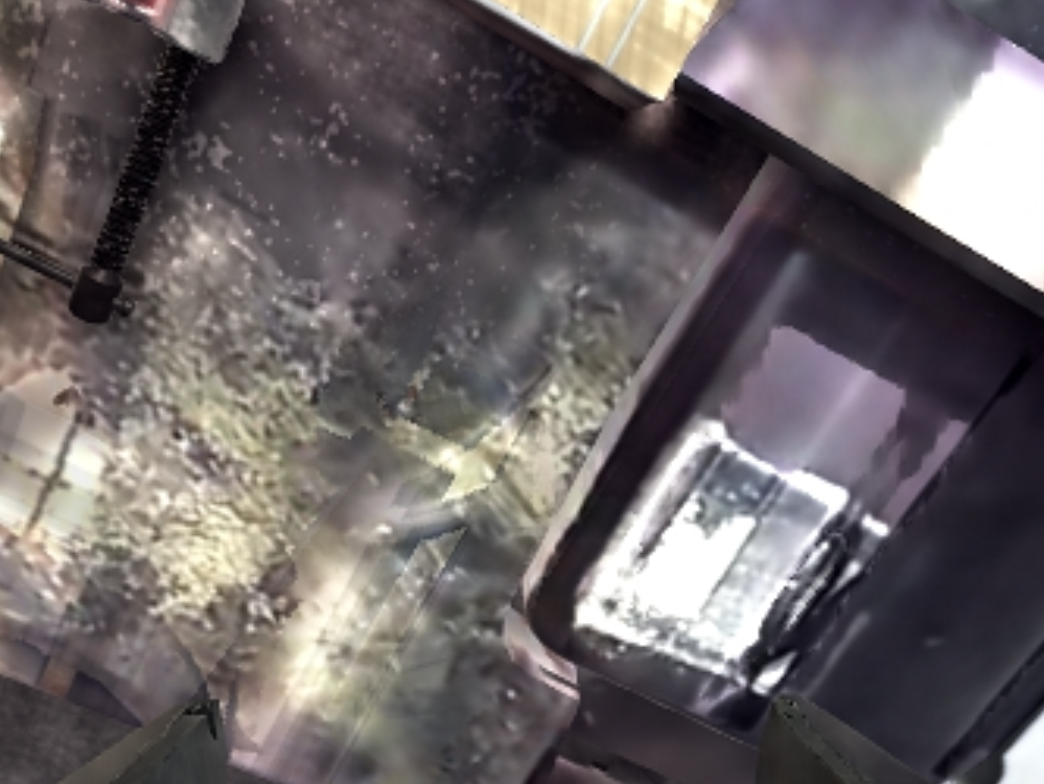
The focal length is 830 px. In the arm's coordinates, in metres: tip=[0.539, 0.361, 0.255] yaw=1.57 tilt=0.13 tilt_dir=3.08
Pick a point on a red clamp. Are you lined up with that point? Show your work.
Red clamp: at (202, 1)
Where the gripper would land: (490, 386)
Gap right in the image ≈ -0.069 m
Gap up in the image ≈ 0.103 m
Image right, in the arm's axes = (cos(yaw), sin(yaw)) = (cos(1.57), sin(1.57)) = (0.001, 1.000)
Image up, in the arm's axes = (-sin(yaw), cos(yaw)) = (-1.000, 0.001)
Move = gap right × image right + gap up × image up = -0.069 × (0.001, 1.000) + 0.103 × (-1.000, 0.001) = (-0.103, -0.069) m
New position = tip + move = (0.539, 0.361) + (-0.103, -0.069) = (0.436, 0.292) m
Distance to move = √((-0.103)² + (-0.069)²) = 0.124 m
Lined up (within 0.02 m)? 0.124 ≥ 0.02, so no
